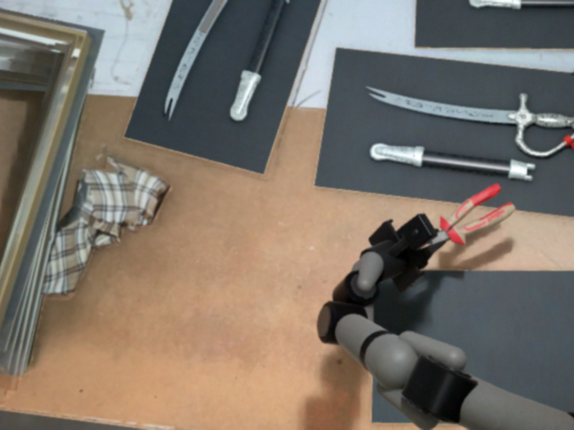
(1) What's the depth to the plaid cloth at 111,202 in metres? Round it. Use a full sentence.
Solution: The distance between the lens and the plaid cloth at 111,202 is 2.7m.
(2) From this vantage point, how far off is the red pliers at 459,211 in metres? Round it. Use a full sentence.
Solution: From the lens, the red pliers at 459,211 are about 2.5m away.
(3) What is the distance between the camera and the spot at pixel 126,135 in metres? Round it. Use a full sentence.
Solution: From where the picture was taken, the spot at pixel 126,135 is about 2.8m away.
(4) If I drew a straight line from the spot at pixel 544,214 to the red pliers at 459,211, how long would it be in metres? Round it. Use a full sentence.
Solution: Measured point to point, the spot at pixel 544,214 and the red pliers at 459,211 are 0.2m apart.
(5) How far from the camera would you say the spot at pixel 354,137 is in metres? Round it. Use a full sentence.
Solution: The camera sees the spot at pixel 354,137 at a depth of 2.7m.
